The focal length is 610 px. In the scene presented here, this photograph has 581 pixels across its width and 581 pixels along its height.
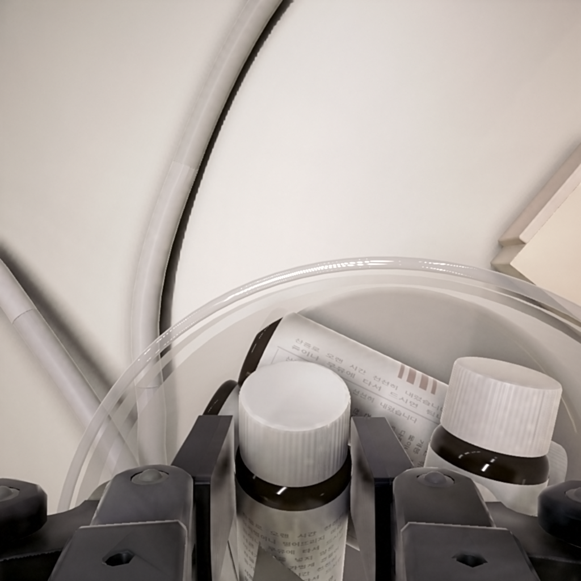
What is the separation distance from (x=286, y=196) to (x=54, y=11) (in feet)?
0.279

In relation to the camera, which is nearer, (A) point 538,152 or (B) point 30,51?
(A) point 538,152

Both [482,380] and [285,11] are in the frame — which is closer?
[482,380]

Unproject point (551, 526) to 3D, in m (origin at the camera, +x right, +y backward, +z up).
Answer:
(0.033, -0.078, -0.030)

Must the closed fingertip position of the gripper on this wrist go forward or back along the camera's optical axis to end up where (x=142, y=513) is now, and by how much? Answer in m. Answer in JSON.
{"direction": "back", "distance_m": 0.057}

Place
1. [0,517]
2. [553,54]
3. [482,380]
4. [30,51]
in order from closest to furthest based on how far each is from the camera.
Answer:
1. [0,517]
2. [482,380]
3. [553,54]
4. [30,51]

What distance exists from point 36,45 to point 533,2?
13.6 centimetres

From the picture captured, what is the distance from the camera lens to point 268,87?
0.545 feet

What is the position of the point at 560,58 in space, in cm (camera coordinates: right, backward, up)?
(6.8, -15.4, 5.8)

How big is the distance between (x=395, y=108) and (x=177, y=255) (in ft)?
0.235

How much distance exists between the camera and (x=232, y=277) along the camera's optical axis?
0.171m

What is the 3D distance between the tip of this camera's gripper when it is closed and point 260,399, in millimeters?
26

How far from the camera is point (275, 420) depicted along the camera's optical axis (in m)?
0.108

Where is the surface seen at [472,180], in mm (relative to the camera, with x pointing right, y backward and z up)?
(47, -159, 29)

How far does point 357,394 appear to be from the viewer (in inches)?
5.57

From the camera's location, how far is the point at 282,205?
16.7cm

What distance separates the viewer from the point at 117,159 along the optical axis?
0.572ft

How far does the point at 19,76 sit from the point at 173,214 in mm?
64

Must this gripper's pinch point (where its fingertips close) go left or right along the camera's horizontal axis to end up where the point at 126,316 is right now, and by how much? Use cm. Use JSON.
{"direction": "left", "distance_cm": 4.7}

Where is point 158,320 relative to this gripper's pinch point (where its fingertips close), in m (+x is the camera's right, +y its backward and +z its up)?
(-0.036, -0.035, 0.029)

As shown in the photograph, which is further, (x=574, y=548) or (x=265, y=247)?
(x=265, y=247)

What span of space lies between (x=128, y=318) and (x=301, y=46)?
89 millimetres

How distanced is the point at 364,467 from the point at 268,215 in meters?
0.082

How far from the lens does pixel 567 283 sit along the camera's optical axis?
5.13 inches

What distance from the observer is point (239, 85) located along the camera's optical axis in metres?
0.167

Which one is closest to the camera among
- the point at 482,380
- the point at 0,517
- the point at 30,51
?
the point at 0,517

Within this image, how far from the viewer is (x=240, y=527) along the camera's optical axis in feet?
0.413
